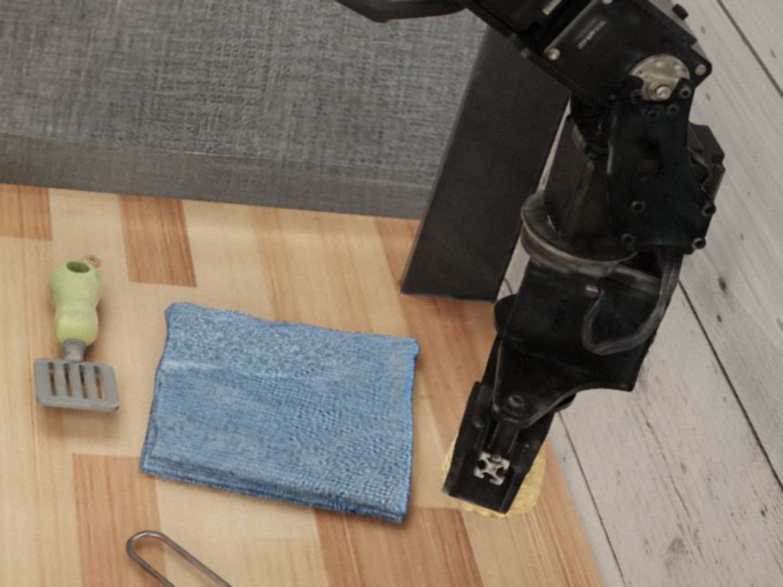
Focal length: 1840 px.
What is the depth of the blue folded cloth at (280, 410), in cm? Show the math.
Physical size ≈ 10.5 cm
Edge pixels: (154, 389), (412, 432)
Apparent size = √((412 − 154)² + (432 − 389)²) = 262 px
Depth = focal length × physical size / apparent size = 1840 × 10.5 / 262 = 73.7 cm
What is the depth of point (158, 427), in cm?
70.5
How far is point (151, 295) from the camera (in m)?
0.783
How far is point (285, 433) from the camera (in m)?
0.719
